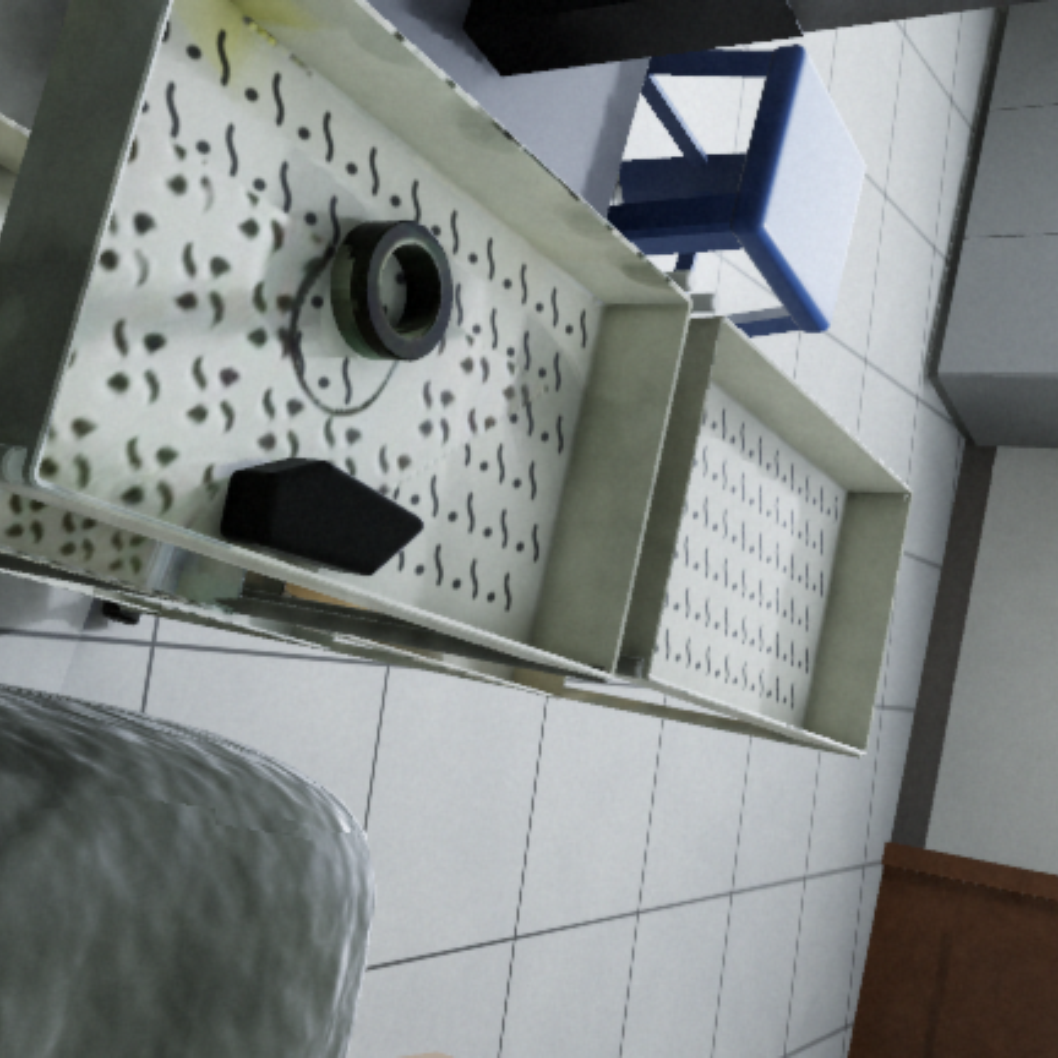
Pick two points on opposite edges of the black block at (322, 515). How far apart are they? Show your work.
Real size ≈ 3.7 cm
Edge pixels: (309, 562), (337, 465)
Size in pixels = sqrt((337 - 309)^2 + (562 - 465)^2) = 101 px
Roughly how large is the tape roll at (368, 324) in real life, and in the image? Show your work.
Real size ≈ 5.3 cm
Edge pixels: (391, 220), (391, 360)
Size in pixels = 360 - 220 = 140 px
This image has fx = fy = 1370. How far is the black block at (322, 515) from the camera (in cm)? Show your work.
Distance = focal length * real size / size in pixels = 1370 * 3.7 / 101 = 50.2 cm
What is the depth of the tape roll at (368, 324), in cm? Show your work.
Distance = focal length * real size / size in pixels = 1370 * 5.3 / 140 = 51.9 cm
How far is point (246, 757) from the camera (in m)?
1.17
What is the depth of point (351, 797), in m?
1.75
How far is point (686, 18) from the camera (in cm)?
131.5
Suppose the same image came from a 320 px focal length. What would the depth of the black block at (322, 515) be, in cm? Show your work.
Distance = focal length * real size / size in pixels = 320 * 3.7 / 101 = 11.7 cm
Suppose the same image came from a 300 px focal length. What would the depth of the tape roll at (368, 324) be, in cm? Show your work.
Distance = focal length * real size / size in pixels = 300 * 5.3 / 140 = 11.4 cm
